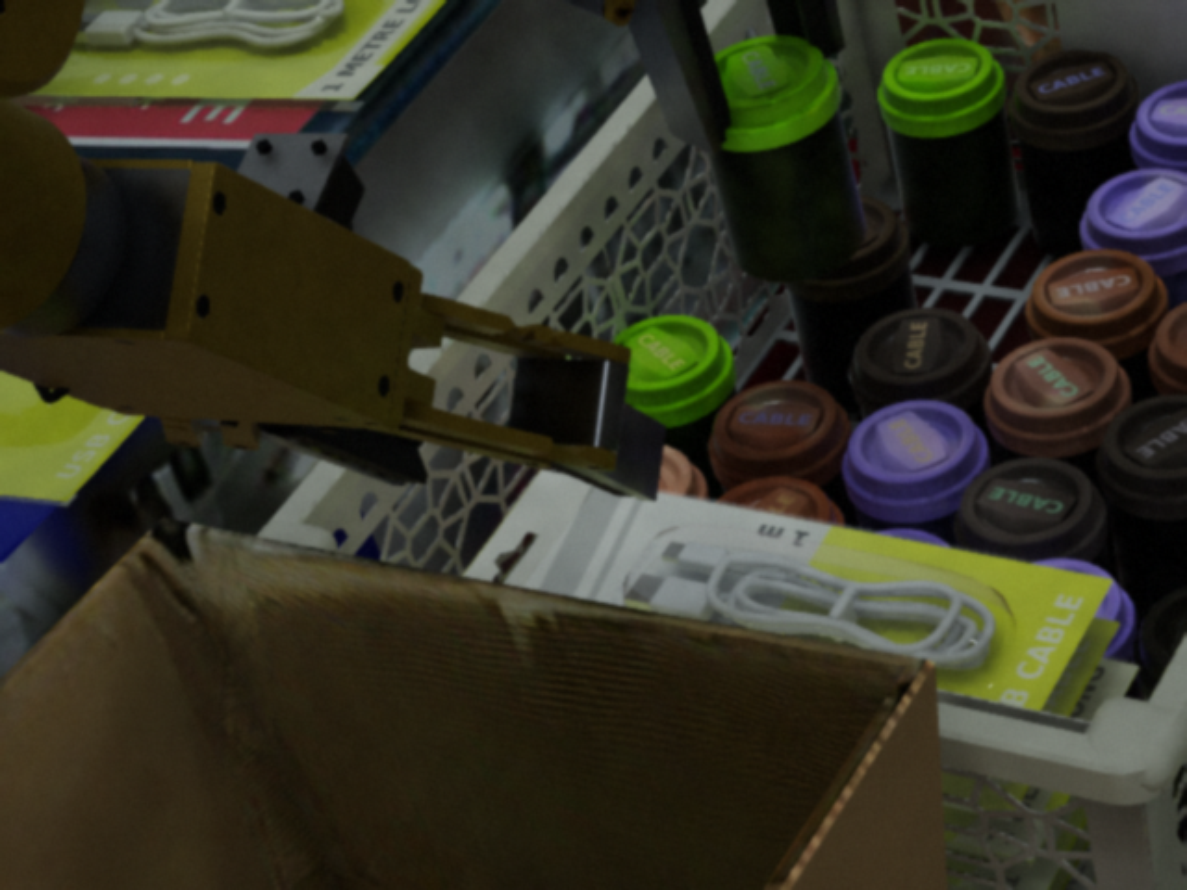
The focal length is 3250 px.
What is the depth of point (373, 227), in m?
1.142
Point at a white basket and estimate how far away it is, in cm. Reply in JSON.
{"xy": [1123, 744], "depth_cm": 89.5}
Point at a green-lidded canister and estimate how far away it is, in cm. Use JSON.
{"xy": [774, 102], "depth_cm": 108.3}
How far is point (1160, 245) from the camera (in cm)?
118.7
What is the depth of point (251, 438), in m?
0.851
